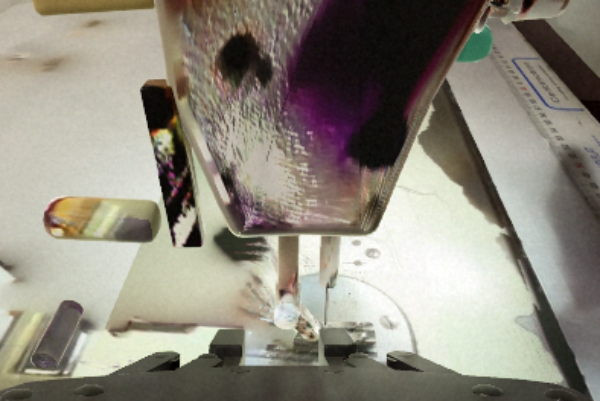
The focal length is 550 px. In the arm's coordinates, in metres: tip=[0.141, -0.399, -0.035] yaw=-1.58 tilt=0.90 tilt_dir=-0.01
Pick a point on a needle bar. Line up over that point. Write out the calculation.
Needle bar: at (326, 258)
Where the gripper would land: below the picture
Gap right in the picture ≈ 0.016 m
Gap up in the picture ≈ 0.038 m
Picture right, in the arm's axes = (cos(yaw), sin(yaw)) = (cos(-1.58), sin(-1.58)) = (-0.009, -1.000)
Picture up, in the arm's axes = (-sin(yaw), cos(yaw)) = (1.000, -0.009)
Move = gap right · picture right + gap up · picture up = 0.016 · (-0.009, -1.000) + 0.038 · (1.000, -0.009) = (0.038, -0.016) m
New position = tip + move = (0.141, -0.399) + (0.038, -0.016) = (0.179, -0.415) m
Distance to move = √(0.038² + (-0.016)²) = 0.041 m
Lined up before moving (within 0.02 m)? 0.041 ≥ 0.02, so no
